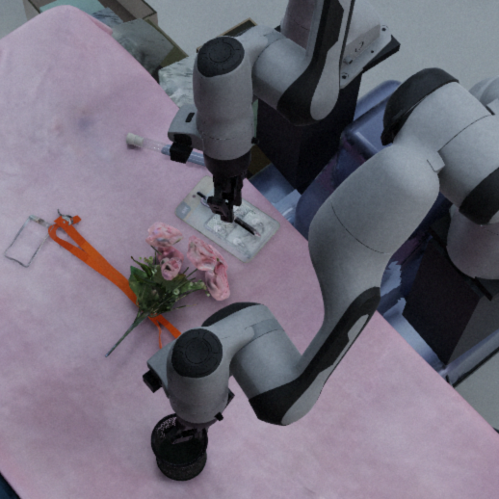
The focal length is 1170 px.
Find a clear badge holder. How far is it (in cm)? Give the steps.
Pixel: (20, 252)
Endpoints: (14, 261), (42, 219)
Span in pixels = √((42 - 14)² + (261 - 219)²) = 50 px
Actual span ≈ 9.6 cm
Distance = focal length · actual span / span in pixels = 1170 · 9.6 / 50 = 224.6 cm
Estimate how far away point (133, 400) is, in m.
1.996
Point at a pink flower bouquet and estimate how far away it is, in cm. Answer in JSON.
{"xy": [157, 296], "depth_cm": 204.8}
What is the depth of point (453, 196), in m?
1.468
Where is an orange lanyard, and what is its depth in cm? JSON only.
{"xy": [67, 223], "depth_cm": 211.3}
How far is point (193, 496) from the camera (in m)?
1.933
